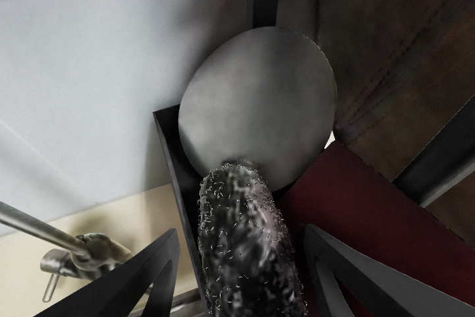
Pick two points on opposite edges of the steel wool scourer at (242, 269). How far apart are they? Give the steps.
Actual span ≈ 4.5 cm
Opposite edges: (204, 277), (293, 259)
Span in pixels = √((293 − 204)² + (277 − 259)²) = 91 px
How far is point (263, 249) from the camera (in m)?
0.105
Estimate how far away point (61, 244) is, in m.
0.144
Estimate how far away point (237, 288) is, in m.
0.104
